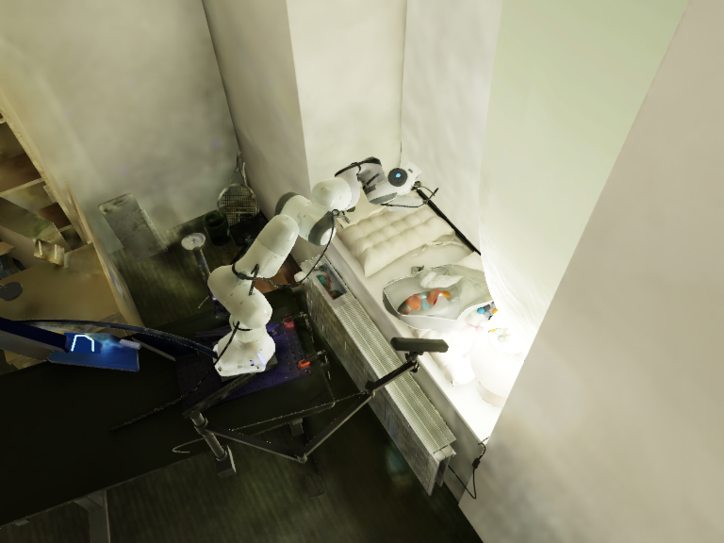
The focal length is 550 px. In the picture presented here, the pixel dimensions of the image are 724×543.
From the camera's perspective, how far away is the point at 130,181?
305.9 centimetres

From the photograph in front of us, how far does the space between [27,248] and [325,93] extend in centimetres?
156.4

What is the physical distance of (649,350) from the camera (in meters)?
0.967

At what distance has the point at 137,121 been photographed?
2.836 meters

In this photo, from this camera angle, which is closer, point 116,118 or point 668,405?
point 668,405

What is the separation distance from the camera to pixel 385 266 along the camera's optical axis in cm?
227.0

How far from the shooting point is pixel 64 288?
7.356ft

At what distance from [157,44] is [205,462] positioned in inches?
78.49

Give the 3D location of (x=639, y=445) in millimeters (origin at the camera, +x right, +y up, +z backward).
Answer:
(562, -352, -1105)

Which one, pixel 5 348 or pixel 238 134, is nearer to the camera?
pixel 5 348

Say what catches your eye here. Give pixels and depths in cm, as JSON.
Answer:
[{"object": "multicoloured clothing", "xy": [410, 305], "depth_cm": 201.5}, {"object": "grey mottled cloth", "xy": [430, 277], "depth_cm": 206.0}, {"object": "printed card", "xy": [326, 280], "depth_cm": 248.6}]

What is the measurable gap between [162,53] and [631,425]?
2575 millimetres

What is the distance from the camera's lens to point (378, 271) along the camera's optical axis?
7.390 feet

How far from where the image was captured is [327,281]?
2483mm

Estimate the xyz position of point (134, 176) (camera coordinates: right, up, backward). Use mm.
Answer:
(-1271, 529, -3051)

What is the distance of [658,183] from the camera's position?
80.4 cm

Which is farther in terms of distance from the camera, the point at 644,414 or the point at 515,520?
the point at 515,520

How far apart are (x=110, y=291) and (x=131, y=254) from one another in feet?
3.466
